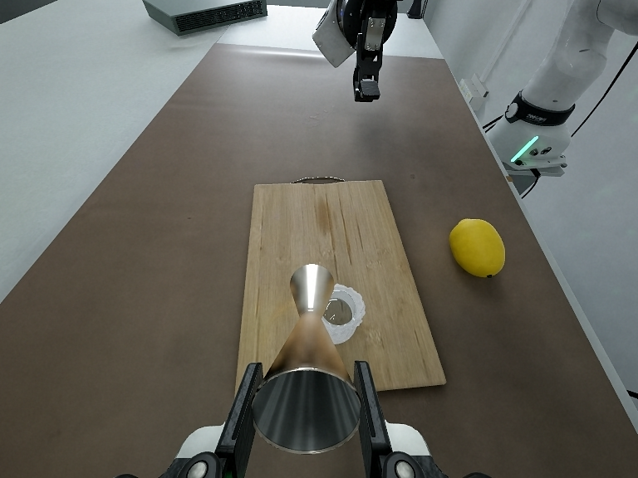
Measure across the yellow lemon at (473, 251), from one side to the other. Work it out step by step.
Actual size ≈ 6.6 cm
Edges: (460, 265), (495, 230)
Size in pixels = √((495 - 460)² + (265 - 230)²) = 49 px
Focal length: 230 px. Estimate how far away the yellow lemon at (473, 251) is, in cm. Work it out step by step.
Distance from the camera = focal length × actual size / size in pixels = 230 × 6.6 / 49 = 31.0 cm
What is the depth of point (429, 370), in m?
0.267
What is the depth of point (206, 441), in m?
0.077
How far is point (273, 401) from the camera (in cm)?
10.9
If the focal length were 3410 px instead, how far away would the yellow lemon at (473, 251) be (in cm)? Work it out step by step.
Distance from the camera = focal length × actual size / size in pixels = 3410 × 6.6 / 49 = 459.3 cm
